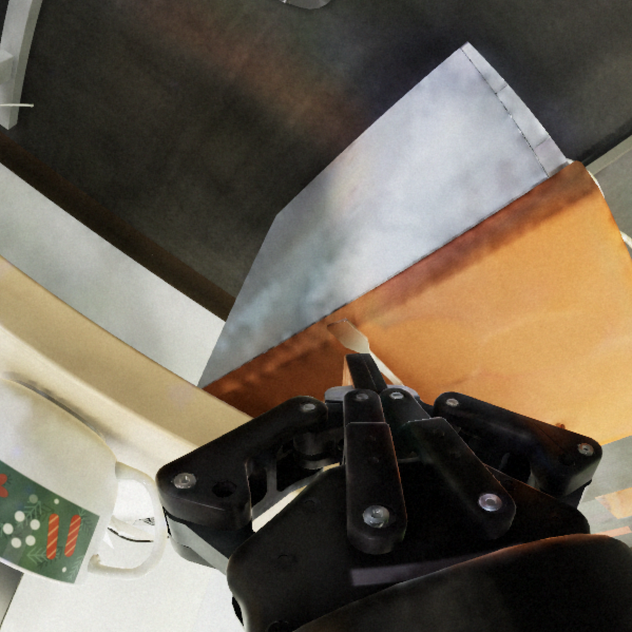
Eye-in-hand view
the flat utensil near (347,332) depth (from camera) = 32.0 cm
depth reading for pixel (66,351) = 13.8 cm
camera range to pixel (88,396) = 14.6 cm
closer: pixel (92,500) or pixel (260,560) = Pixel (260,560)
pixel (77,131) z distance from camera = 81.8 cm
